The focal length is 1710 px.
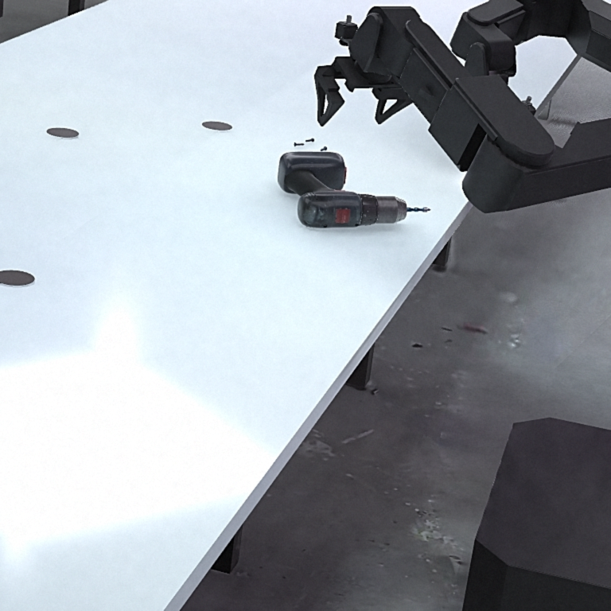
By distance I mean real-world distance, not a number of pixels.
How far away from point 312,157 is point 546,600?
788mm

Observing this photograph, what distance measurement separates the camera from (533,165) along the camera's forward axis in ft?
7.289

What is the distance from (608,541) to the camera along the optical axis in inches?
109.93

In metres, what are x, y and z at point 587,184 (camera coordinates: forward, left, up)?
(2.328, -0.383, 0.165)

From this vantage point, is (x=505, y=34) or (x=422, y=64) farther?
(x=505, y=34)

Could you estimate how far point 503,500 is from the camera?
9.458 feet

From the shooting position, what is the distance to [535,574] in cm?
267.2

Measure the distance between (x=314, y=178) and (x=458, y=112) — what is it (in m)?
0.433

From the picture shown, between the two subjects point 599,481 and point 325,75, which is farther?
point 599,481

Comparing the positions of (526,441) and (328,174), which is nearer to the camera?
(328,174)

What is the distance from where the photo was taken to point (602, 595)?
104.55 inches

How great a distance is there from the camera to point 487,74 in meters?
2.835

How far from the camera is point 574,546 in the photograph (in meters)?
2.763

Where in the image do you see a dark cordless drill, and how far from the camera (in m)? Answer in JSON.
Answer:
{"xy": [297, 173], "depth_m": 2.680}

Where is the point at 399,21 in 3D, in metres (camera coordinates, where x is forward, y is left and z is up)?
(2.409, -0.133, 0.400)

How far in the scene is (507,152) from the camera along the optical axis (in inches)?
87.34

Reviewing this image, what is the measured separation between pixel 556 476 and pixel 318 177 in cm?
71.5

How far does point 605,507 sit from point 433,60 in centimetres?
94.2
